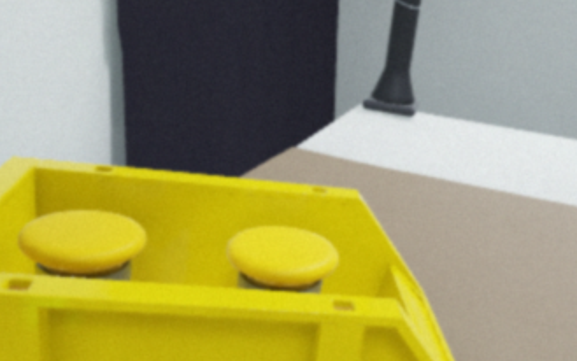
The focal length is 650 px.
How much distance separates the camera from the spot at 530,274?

The spot at 530,274 appears at a camera distance of 40.8 cm.

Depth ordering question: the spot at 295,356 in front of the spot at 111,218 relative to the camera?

yep

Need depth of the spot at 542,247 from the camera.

The range from the camera to the spot at 542,247 is 45.4 cm.

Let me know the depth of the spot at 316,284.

From the viewpoint of this photo, the spot at 316,284 is 23.2 cm away.

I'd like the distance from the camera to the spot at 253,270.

The camera is separated from the spot at 253,270 by 21.8 cm.

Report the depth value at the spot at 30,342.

The distance between the lens and the spot at 30,342 is 18.3 cm.

